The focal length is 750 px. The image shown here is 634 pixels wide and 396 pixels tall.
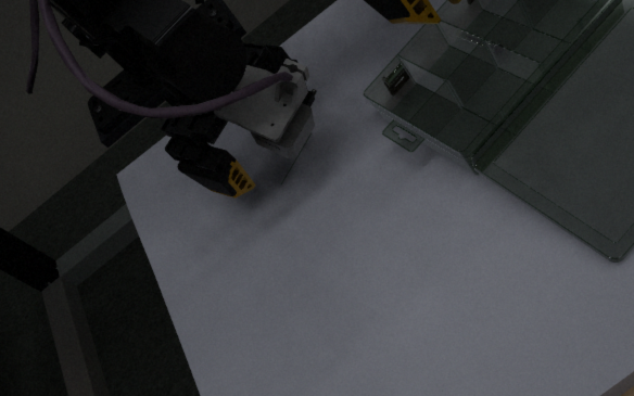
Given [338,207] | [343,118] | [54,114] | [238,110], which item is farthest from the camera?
[54,114]

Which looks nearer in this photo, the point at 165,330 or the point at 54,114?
the point at 165,330

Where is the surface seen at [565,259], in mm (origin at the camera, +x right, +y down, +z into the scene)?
(176, 44, 533)

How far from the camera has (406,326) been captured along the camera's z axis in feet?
1.87

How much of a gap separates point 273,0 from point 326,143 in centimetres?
141.1

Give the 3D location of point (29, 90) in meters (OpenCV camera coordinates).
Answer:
(-0.321, -0.120, 0.841)

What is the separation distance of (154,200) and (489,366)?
41.5cm

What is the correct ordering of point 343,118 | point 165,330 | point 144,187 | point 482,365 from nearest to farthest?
point 482,365, point 343,118, point 144,187, point 165,330

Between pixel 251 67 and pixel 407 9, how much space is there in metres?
0.14

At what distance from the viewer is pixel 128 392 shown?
156.3 centimetres

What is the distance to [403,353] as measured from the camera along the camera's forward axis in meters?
0.56

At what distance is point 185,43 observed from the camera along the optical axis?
20.17 inches

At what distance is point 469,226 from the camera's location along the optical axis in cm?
58.7

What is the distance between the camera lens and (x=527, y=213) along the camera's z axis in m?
0.57

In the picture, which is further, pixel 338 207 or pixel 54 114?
pixel 54 114

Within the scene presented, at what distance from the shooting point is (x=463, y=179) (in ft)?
2.01

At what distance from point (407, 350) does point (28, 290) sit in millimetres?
1570

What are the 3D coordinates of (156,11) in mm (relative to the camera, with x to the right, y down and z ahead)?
(-111, -130, 522)

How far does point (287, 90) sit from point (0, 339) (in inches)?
60.12

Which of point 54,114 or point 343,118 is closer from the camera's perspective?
point 343,118

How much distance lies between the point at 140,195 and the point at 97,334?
98.9 cm

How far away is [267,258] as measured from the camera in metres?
0.67

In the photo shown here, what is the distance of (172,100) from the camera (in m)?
0.89
